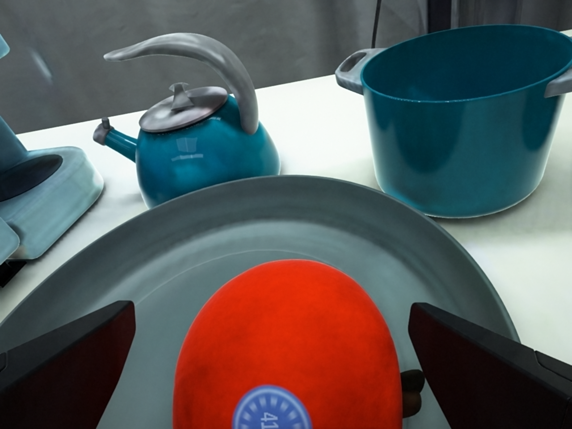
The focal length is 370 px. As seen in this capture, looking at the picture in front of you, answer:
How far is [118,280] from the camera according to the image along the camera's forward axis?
0.249 meters

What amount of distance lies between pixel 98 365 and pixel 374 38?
0.471m

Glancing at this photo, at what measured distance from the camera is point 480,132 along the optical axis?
0.185m

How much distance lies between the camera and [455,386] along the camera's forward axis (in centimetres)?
8.8

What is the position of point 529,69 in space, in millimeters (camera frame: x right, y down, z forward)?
(155, -93, 236)

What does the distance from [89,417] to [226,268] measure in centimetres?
15.7

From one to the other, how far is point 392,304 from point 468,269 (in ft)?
0.145

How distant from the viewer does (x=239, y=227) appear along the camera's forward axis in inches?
10.40

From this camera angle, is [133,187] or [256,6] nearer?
[133,187]

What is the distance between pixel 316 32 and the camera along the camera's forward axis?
880 mm

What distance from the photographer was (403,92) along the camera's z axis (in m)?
0.278

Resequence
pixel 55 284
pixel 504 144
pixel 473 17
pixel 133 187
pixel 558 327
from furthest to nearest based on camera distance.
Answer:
pixel 473 17 > pixel 133 187 > pixel 55 284 > pixel 504 144 > pixel 558 327

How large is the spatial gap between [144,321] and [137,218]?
0.070m

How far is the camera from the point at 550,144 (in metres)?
0.209

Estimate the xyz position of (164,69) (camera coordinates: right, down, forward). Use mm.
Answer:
(-317, -378, 964)

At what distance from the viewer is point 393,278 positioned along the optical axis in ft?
0.656

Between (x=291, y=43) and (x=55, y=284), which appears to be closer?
(x=55, y=284)

